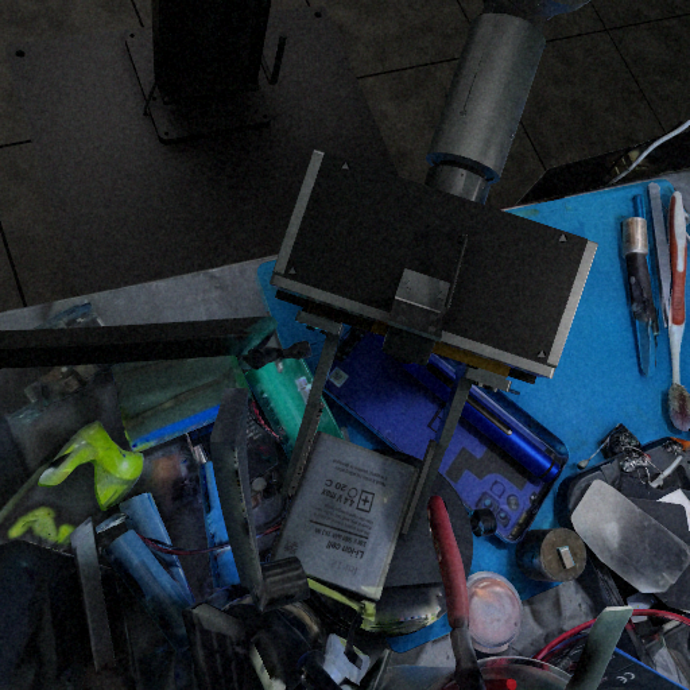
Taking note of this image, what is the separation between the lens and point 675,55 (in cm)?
176.8

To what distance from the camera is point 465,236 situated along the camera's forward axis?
0.352 m

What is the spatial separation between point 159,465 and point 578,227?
36.4cm

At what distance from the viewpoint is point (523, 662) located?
28.1cm

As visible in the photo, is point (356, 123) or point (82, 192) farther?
point (356, 123)

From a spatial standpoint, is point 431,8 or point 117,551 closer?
point 117,551

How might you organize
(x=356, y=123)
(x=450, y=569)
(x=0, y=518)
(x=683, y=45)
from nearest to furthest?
(x=450, y=569) → (x=0, y=518) → (x=356, y=123) → (x=683, y=45)

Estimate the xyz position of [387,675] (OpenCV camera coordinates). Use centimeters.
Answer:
(2.3, 17.8, 36.7)

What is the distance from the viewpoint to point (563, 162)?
5.138ft

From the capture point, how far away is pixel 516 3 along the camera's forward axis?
0.366 metres

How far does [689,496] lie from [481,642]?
172 millimetres

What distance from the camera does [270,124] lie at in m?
1.029

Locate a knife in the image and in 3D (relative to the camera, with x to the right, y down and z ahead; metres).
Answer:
[638,244], at (0.225, -0.077, 0.522)

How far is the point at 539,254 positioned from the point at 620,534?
19.6 centimetres

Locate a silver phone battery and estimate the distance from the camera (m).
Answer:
(352, 491), 0.390 m

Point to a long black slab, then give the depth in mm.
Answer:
[244,333], 314 mm

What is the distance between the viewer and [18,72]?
37.74 inches

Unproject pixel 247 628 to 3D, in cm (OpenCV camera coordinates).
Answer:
(-4.7, 13.6, 32.6)

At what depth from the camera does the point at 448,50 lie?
1590 millimetres

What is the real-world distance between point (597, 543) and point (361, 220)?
0.827ft
